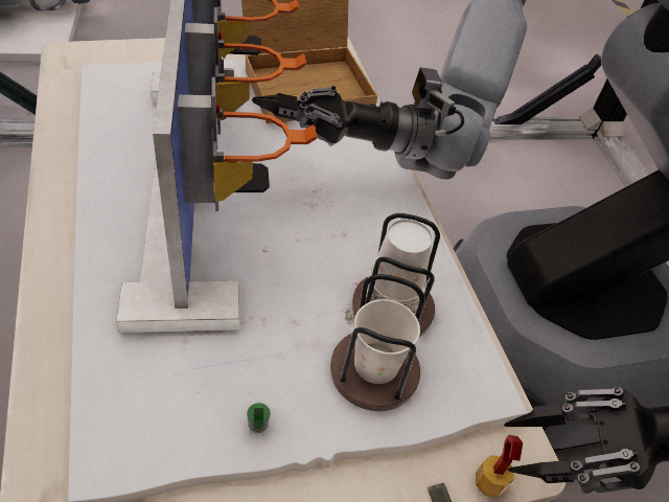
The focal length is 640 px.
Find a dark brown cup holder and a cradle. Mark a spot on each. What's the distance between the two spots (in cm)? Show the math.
Dark brown cup holder: pixel (375, 396), depth ≈ 73.3 cm
Cradle: pixel (256, 177), depth ≈ 75.8 cm
Difference in the image plane ≈ 29.0 cm
Depth difference = 75.8 − 73.3 = 2.5 cm
Straight-line distance = √(difference in the image plane² + depth difference²) = √(29.0² + 2.5²) = 29.1 cm
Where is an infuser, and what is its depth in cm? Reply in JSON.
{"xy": [257, 411], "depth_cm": 64.8}
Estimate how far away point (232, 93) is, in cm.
79.4
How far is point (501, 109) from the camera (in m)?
2.301
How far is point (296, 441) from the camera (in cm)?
69.9
